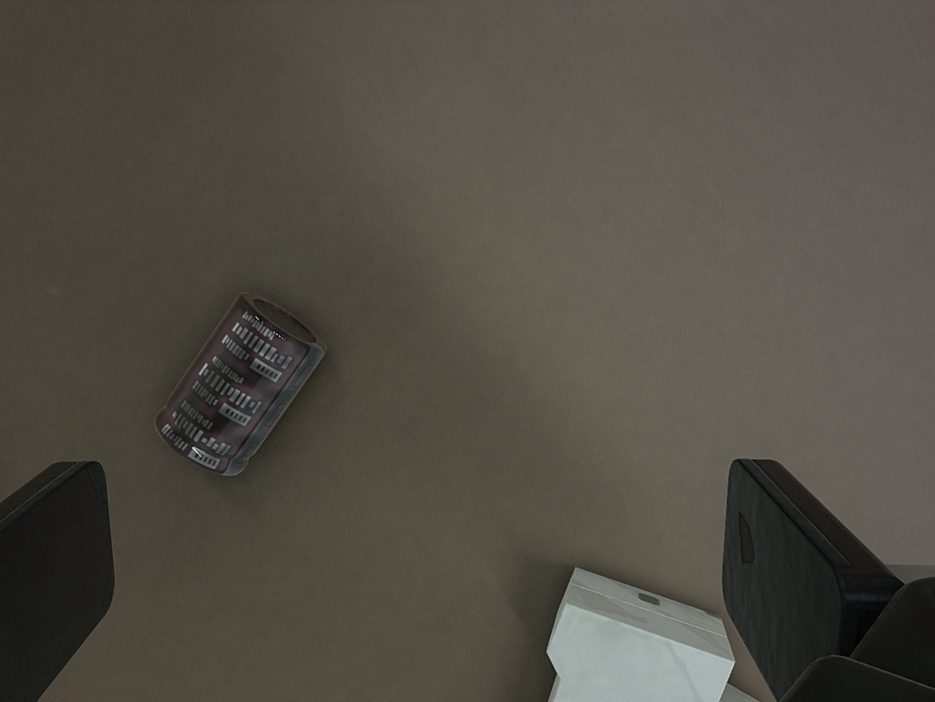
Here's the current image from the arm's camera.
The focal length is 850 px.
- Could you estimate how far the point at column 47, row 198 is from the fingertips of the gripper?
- ~21.1 cm
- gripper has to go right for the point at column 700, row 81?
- yes
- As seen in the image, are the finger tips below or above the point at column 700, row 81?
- below
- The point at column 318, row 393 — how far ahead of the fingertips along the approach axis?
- ~12.9 cm
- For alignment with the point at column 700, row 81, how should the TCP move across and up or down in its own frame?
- 7.3 cm right, 7.3 cm up
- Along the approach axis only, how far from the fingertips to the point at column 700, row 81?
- ~12.8 cm
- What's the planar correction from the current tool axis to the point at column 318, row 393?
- 3.9 cm left, 1.9 cm down
